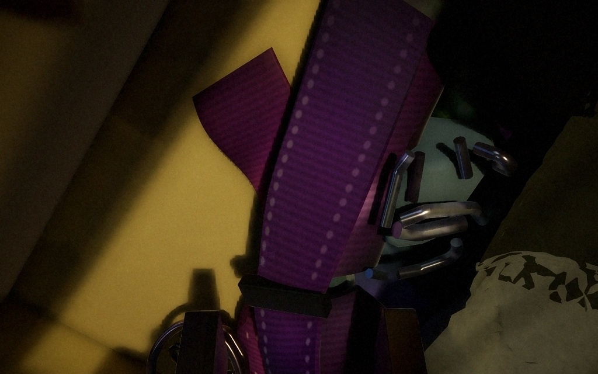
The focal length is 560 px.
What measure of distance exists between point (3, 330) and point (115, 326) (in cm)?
3.7

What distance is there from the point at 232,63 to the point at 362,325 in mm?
74

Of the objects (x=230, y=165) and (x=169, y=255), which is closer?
(x=230, y=165)

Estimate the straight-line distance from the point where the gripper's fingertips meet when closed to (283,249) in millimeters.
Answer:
18

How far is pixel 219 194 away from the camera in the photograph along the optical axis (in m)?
0.170

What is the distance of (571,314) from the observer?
112 millimetres

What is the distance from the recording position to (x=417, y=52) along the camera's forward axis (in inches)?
4.70

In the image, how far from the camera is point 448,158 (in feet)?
0.415

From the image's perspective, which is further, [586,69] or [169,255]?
[169,255]

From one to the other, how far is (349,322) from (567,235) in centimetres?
5.4

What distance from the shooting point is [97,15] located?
8.1 cm

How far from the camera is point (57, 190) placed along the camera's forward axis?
15.8 cm

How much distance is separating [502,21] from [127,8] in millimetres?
65

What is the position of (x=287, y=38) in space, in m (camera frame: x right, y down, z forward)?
(-0.003, -0.037, 0.140)

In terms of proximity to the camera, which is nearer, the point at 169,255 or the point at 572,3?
the point at 572,3

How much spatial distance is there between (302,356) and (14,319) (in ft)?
0.404

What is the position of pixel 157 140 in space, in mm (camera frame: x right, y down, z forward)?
(-41, -13, 162)

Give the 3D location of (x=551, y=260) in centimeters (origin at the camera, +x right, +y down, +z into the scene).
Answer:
(5.0, 1.5, 11.2)

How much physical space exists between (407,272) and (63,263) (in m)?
0.122

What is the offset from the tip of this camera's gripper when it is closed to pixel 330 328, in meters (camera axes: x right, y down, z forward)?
(0.007, 0.003, 0.013)

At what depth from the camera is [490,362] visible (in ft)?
0.387

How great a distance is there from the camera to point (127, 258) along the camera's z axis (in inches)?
7.42

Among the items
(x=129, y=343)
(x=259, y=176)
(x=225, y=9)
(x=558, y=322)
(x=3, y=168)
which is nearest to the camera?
(x=3, y=168)

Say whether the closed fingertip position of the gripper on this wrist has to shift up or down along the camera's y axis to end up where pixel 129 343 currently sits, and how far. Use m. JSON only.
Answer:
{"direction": "down", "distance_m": 0.028}

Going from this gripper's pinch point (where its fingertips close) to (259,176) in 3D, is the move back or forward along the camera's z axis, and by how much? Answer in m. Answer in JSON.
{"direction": "forward", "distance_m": 0.037}

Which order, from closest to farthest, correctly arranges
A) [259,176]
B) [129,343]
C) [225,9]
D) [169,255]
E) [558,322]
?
[558,322]
[225,9]
[259,176]
[169,255]
[129,343]

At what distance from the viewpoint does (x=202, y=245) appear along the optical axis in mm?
182
